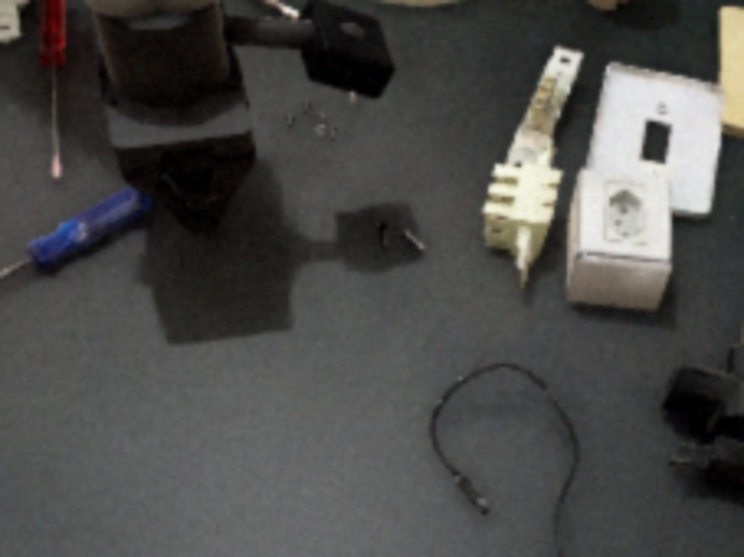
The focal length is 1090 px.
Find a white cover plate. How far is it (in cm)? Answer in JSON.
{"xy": [676, 113], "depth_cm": 71.8}
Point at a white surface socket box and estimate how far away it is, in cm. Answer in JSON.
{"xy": [621, 224], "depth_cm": 62.4}
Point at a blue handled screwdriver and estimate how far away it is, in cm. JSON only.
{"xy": [103, 221], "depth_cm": 60.8}
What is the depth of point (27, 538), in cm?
52.3
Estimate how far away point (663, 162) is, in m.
0.698
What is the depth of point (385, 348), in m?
0.601
